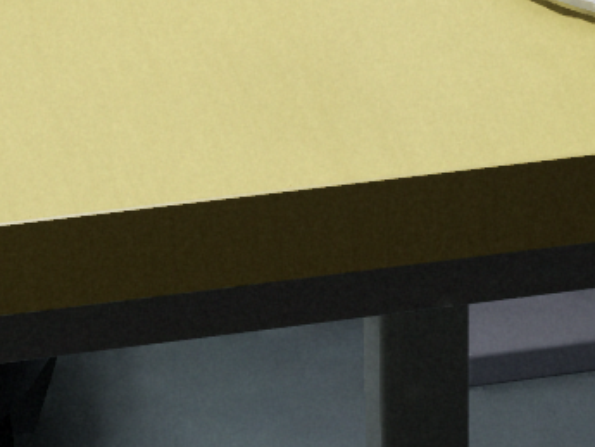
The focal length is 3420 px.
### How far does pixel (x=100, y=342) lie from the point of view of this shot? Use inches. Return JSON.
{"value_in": 33.9}

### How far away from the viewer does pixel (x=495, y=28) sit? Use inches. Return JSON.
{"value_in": 34.3}

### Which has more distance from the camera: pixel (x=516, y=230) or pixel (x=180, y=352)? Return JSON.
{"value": "pixel (x=180, y=352)"}

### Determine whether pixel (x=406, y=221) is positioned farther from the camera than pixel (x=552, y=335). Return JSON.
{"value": false}

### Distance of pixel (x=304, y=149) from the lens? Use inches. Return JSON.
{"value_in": 32.2}

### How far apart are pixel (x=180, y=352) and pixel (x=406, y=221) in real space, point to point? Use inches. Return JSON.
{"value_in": 53.1}

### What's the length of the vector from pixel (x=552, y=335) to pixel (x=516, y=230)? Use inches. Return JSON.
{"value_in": 51.2}

